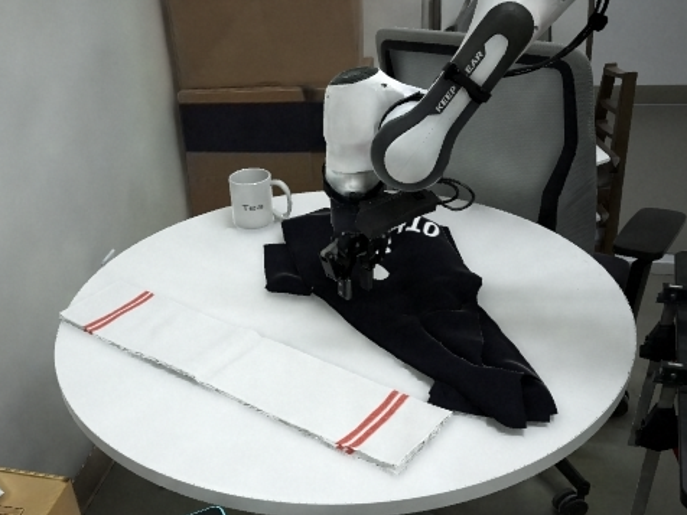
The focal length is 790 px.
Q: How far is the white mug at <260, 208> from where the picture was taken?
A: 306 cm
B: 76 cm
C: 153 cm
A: C
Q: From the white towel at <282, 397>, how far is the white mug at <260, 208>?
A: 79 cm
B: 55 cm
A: B
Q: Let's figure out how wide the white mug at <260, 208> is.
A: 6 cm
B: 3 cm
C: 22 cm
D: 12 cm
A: D
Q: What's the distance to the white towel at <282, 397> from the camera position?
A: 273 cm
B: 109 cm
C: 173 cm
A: B
